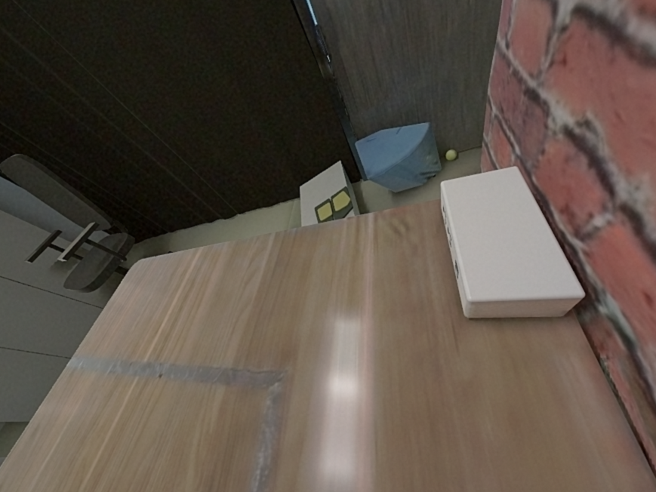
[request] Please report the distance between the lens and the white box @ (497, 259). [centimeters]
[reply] The white box @ (497, 259) sits about 18.7 centimeters away.
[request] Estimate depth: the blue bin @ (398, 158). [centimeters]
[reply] The camera is 117.1 centimeters from the blue bin @ (398, 158).
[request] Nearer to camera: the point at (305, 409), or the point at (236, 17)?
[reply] Should be the point at (305, 409).
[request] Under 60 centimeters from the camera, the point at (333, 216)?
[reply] no
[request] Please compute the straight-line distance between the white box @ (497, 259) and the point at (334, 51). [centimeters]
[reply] Straight line: 134.5 centimeters.
